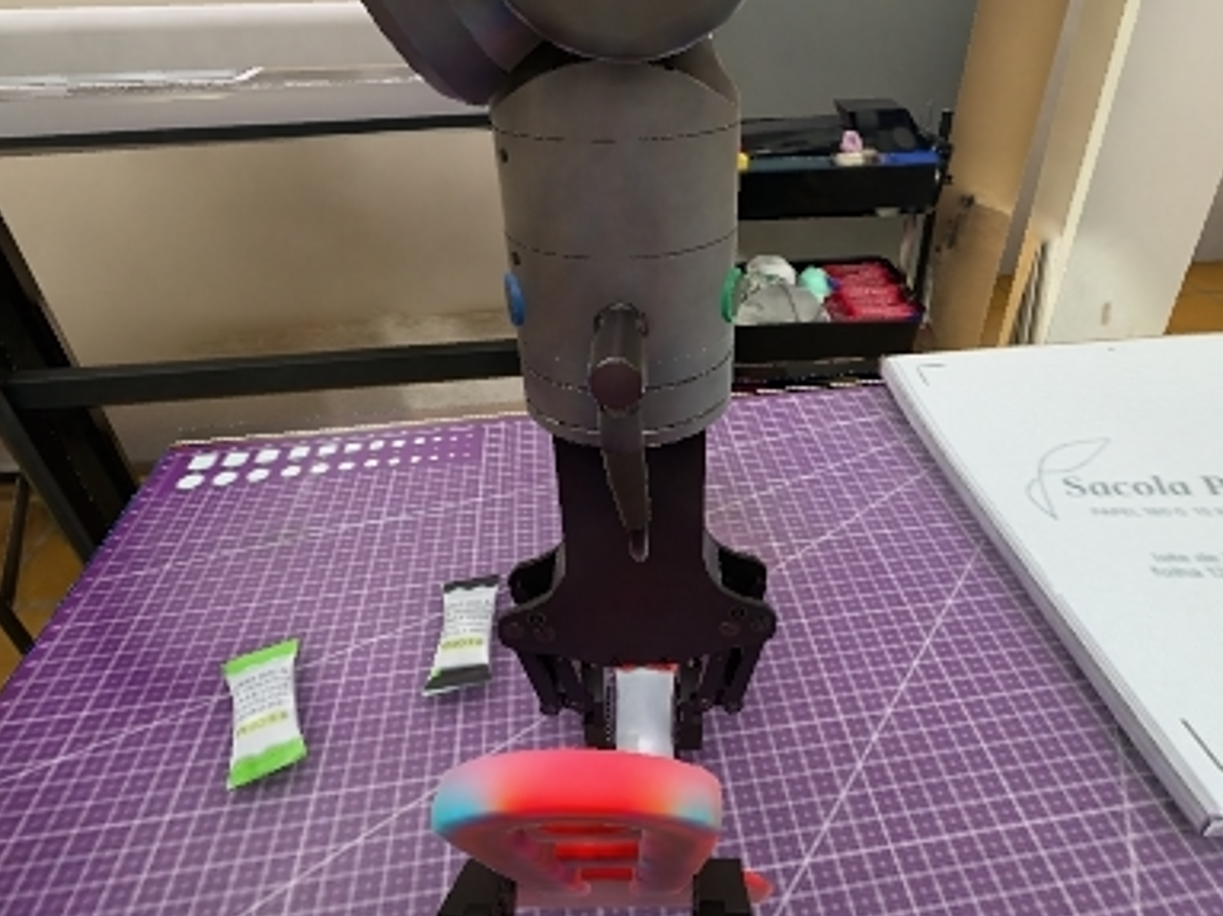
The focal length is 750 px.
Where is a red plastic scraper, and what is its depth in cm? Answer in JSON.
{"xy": [592, 828], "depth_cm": 10.4}
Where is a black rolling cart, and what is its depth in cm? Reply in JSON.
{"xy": [866, 161], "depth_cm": 119.0}
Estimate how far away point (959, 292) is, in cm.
153.0
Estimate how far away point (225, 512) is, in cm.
40.1
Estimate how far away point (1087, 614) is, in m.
0.318
